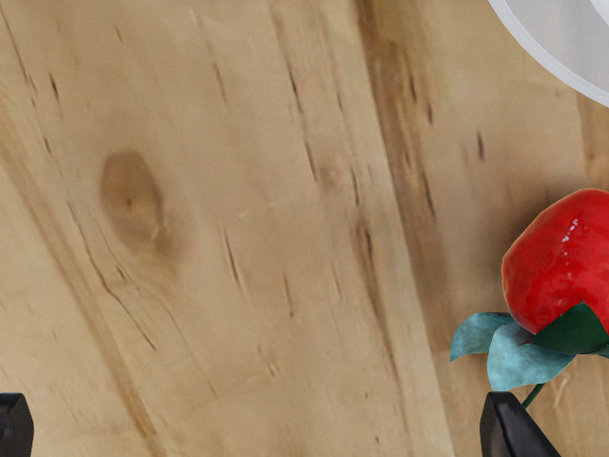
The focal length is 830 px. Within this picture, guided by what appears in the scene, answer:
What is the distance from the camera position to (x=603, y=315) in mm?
176

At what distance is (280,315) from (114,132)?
0.066m

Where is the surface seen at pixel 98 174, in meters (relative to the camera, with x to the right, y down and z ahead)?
(-0.052, -0.014, 0.211)

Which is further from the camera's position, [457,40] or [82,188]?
[82,188]

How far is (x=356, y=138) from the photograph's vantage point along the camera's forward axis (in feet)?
0.647

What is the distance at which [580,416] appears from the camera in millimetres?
234

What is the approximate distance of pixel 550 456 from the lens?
11.5 centimetres

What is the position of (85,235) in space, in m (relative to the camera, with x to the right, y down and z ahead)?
(-0.059, 0.002, 0.221)

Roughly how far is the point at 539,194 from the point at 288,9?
2.89 inches

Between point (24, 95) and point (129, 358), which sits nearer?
point (24, 95)

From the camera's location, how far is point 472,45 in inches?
7.18

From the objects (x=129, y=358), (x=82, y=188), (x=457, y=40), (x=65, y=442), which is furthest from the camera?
(x=65, y=442)

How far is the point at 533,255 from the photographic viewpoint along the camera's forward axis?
0.182 m

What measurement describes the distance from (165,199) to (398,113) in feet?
0.209

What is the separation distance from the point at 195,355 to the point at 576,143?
0.119 m

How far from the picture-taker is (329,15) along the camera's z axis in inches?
7.19

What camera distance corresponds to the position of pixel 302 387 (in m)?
0.240
